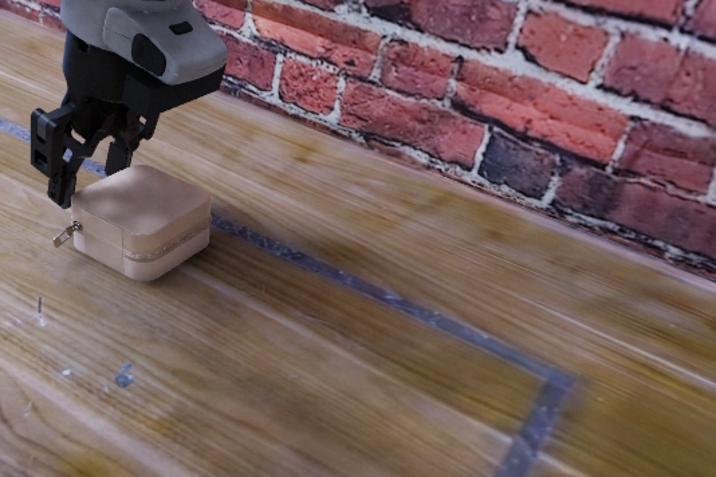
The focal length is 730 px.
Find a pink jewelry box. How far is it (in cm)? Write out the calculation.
Pixel: (161, 207)
Opposite edges: (73, 194), (203, 248)
Size in pixels = √((203 - 73)² + (248 - 194)²) = 141 px
Physical size ≈ 12.5 cm
Depth = focal length · physical size / size in pixels = 730 · 12.5 / 141 = 64.7 cm
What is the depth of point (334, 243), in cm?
72.0
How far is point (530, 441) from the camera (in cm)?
53.2
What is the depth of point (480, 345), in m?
0.616
